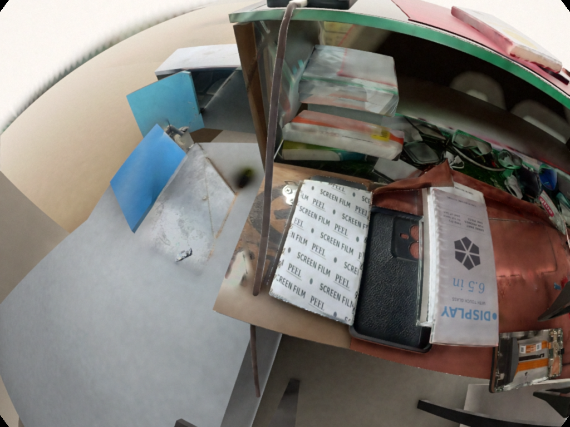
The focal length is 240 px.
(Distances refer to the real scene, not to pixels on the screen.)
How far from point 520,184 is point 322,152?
368 mm

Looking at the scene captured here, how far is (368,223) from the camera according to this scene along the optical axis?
0.259 meters

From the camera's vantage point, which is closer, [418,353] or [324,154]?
[418,353]

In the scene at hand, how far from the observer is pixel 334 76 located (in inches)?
12.05

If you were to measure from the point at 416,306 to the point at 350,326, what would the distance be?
0.077 meters

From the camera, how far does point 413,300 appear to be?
217 millimetres

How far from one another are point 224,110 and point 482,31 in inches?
70.17

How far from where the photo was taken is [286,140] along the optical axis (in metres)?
0.340

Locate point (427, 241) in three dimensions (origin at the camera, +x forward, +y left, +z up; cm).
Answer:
(23.0, -15.6, -3.1)

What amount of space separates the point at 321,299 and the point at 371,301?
5.3 cm

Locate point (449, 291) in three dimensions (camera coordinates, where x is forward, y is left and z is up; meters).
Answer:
(0.185, -0.158, -0.075)

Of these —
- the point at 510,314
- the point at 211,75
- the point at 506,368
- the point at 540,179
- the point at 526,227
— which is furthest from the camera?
the point at 211,75

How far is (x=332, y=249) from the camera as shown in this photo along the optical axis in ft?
0.809

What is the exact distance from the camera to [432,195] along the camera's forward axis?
25.2 cm

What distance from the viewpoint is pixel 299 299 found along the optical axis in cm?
22.2

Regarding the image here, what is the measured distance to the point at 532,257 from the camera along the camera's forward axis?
218 mm

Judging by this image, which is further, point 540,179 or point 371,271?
point 540,179
